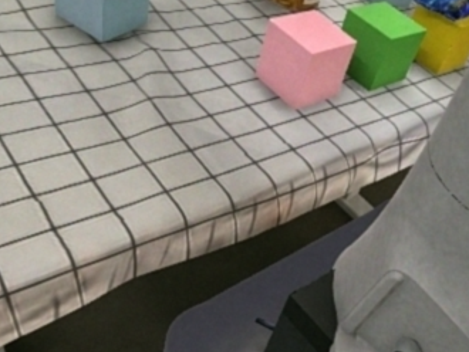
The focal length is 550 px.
width across the pink cube near [303, 53] (inches): 3.8
sensor-to-green cube near [378, 40] distance (inches): 24.3
